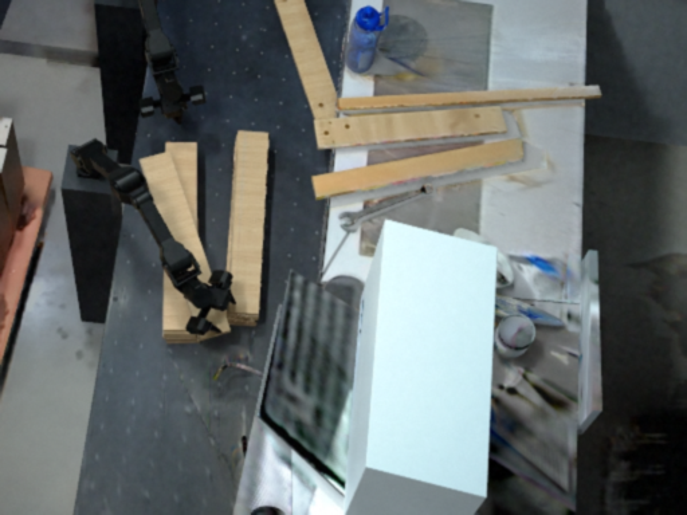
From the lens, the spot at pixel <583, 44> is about 4.5m away.
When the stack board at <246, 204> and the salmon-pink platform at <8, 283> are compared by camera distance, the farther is the salmon-pink platform.
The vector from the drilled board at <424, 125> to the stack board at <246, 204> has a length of 0.6m.
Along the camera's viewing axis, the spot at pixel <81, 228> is 4.4m out.
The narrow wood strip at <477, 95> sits 4.4m from the camera.
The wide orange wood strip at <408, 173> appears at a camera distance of 4.3m.
